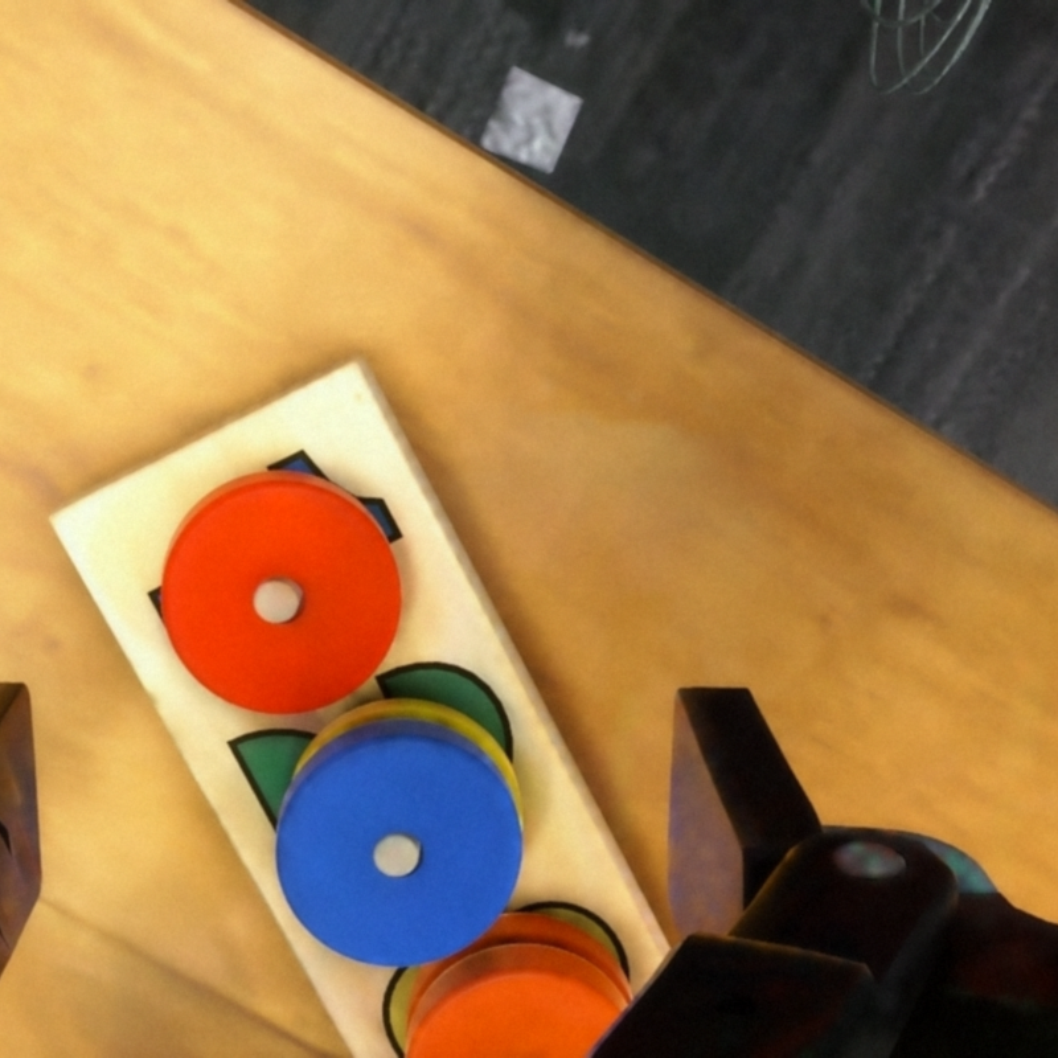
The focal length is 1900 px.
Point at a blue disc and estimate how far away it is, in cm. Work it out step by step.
Location: (460, 848)
Endpoints: (398, 718), (398, 966)
Size in the image = 966 - 718 = 248 px
Physical size ≈ 3.8 cm
Depth = focal length · physical size / size in the image = 1900 · 3.8 / 248 = 29.1 cm
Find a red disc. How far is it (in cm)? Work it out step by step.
Location: (304, 517)
Endpoints: (281, 470), (281, 713)
Size in the image = 713 - 470 = 243 px
Physical size ≈ 3.7 cm
Depth = focal length · physical size / size in the image = 1900 · 3.7 / 243 = 28.9 cm
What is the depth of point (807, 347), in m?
1.17
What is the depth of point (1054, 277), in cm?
116.5
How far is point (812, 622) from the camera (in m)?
0.31
